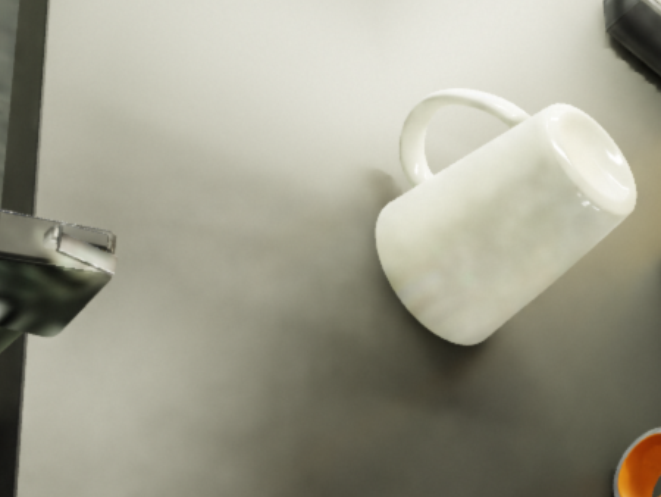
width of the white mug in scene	11.8 cm
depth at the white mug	52.8 cm
